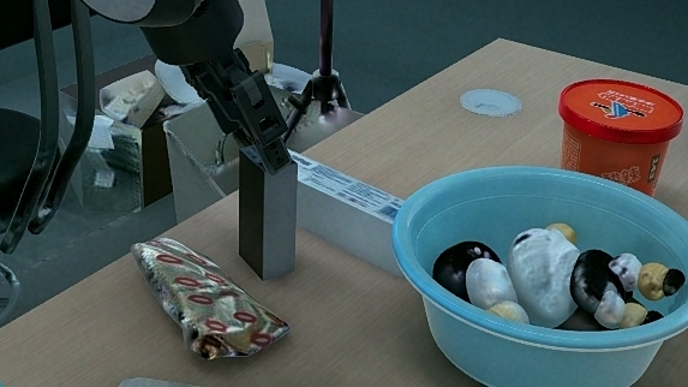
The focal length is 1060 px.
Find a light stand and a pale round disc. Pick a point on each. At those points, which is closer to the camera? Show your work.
Light stand: at (331, 85), depth ~ 214.6 cm
Pale round disc: at (471, 100), depth ~ 125.4 cm
Comparison: 125.4 < 214.6
Closer to the camera: pale round disc
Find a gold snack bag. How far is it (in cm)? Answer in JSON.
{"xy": [239, 325], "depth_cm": 82.4}
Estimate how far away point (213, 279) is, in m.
0.870
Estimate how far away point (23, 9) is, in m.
1.141
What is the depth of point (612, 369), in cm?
75.5
